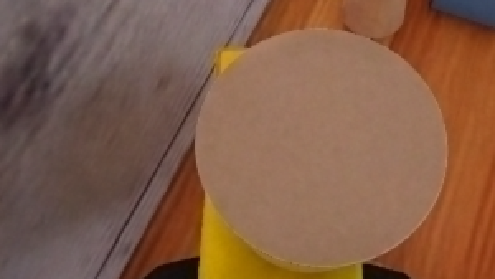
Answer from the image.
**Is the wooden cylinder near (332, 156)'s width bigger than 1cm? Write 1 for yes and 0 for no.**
1

